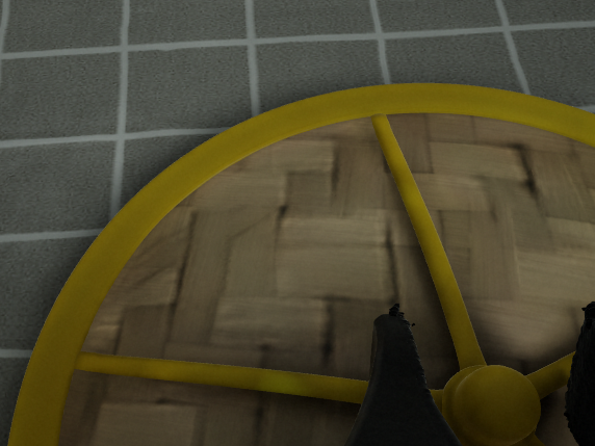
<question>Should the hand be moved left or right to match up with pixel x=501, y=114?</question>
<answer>right</answer>
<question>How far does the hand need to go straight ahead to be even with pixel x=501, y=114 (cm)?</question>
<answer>8.1 cm</answer>
